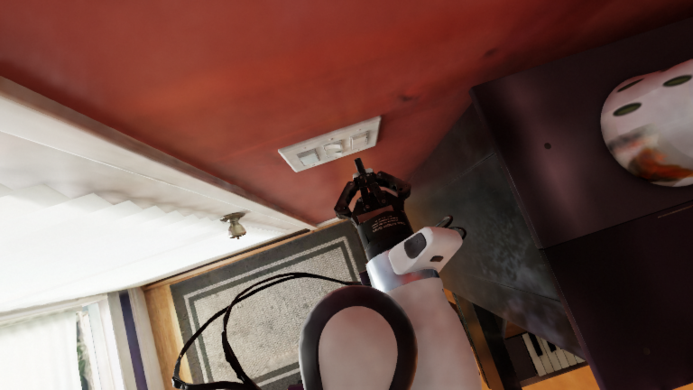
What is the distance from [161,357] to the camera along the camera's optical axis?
1546mm

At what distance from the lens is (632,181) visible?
335 mm

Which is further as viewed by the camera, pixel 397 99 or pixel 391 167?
pixel 391 167

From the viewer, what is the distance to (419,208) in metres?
0.899

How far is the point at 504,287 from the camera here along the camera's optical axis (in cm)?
48.9

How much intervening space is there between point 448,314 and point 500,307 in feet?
0.979

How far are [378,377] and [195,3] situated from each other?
0.286 metres

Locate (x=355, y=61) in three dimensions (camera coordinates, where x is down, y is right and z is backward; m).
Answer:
(-0.138, 0.010, -0.289)

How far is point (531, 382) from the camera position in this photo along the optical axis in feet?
2.678

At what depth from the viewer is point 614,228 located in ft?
1.071

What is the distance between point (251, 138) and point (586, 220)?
16.81 inches

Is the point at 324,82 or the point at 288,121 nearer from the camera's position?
the point at 324,82

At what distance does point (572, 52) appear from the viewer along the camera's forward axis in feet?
1.462

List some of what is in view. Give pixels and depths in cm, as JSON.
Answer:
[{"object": "switch plate", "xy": [318, 143], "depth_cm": 44.7}, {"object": "white key", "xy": [533, 354], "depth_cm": 81.2}]

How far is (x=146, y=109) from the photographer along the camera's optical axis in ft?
0.841

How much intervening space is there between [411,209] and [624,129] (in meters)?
0.697

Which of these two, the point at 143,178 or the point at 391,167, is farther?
the point at 391,167

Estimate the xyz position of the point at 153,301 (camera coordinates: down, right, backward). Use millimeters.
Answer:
(613, -1104, -1600)
